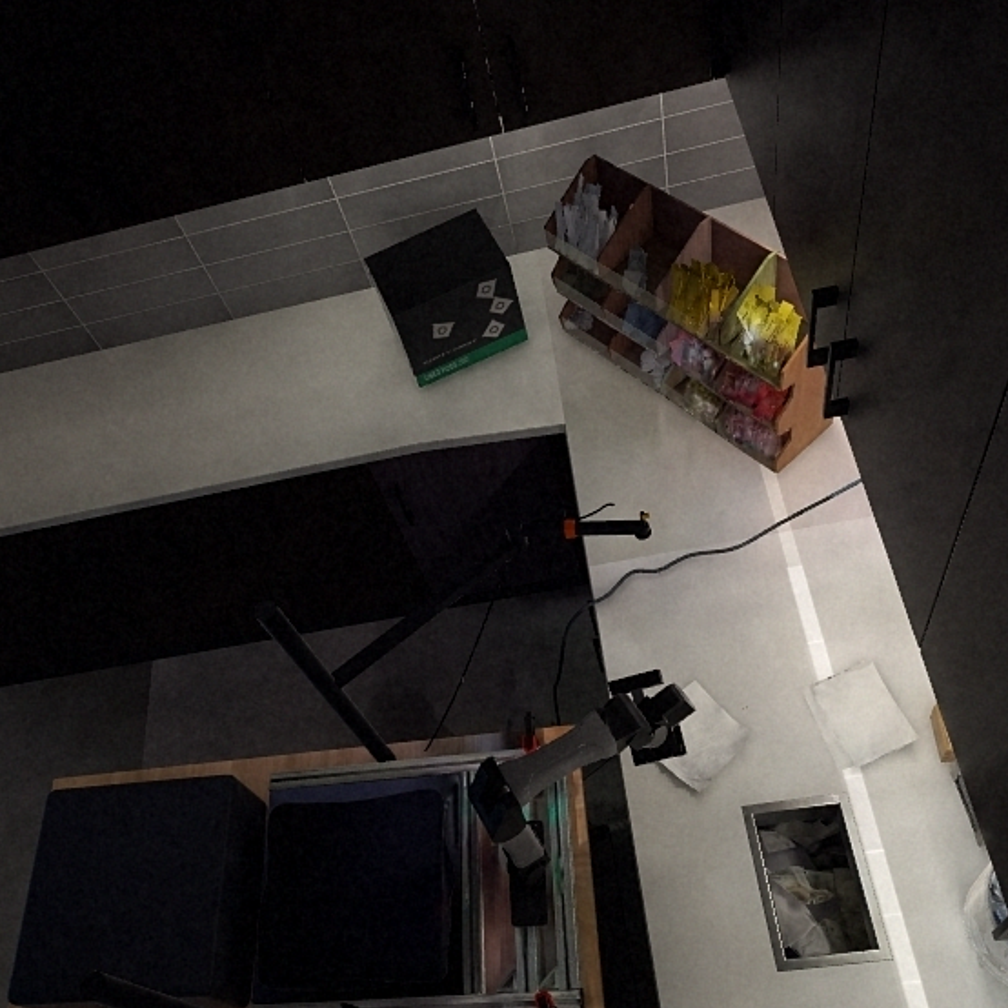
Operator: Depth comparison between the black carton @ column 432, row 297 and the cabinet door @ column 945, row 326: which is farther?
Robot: The black carton
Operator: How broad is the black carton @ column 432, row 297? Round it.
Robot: 1 foot
